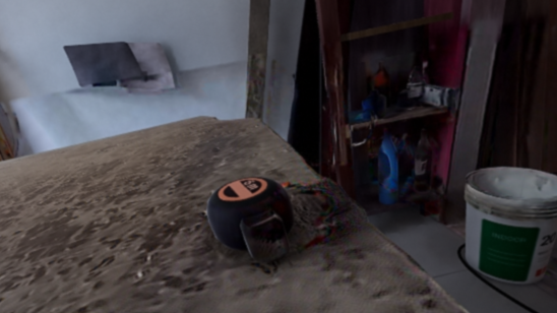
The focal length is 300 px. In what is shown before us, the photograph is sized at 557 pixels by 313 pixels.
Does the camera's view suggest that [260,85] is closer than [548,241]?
No

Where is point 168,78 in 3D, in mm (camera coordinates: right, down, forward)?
(-548, -378, 1423)

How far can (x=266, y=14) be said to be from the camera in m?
1.424

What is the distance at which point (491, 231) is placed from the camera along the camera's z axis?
1.206 meters

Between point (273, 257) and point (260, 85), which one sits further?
point (260, 85)

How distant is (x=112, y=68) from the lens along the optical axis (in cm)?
132.9

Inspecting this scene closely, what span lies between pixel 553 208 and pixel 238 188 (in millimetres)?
1297

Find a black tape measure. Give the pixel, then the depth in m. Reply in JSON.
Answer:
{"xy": [243, 204], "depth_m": 0.207}

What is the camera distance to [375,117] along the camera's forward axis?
1.404m

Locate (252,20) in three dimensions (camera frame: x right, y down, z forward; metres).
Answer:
(-0.132, -0.623, 1.412)

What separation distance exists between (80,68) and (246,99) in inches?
30.97

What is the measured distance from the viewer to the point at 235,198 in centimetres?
21.4

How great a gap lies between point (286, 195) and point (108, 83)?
1439mm

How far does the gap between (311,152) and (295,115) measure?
0.693 feet

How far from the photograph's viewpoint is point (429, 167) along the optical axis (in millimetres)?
1558

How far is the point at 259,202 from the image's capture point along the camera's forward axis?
0.209 m

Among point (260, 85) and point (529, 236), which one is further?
point (260, 85)

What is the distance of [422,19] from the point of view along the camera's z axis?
1290 millimetres

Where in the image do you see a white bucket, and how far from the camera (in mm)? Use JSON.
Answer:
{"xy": [498, 206], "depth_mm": 1160}
